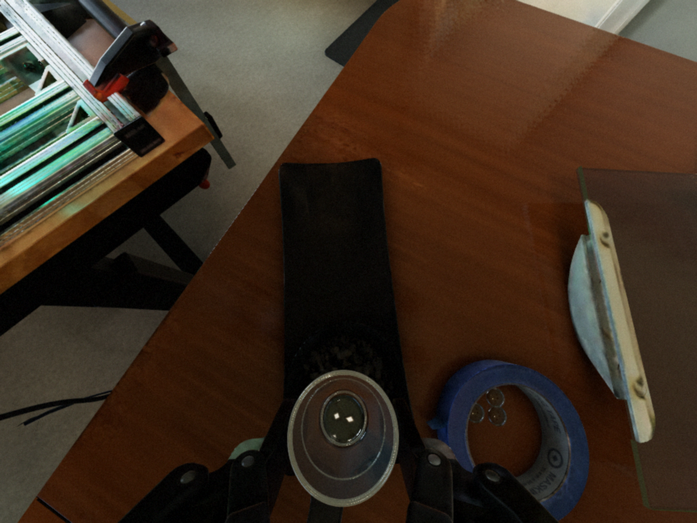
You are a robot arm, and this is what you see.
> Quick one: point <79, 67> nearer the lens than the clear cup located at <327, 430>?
nope
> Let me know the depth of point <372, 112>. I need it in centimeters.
29.0 cm
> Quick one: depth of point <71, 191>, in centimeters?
28.3 cm
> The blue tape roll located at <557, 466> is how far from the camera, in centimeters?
18.2 cm
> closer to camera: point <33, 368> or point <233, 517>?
point <233, 517>
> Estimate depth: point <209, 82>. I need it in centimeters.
127.9 cm
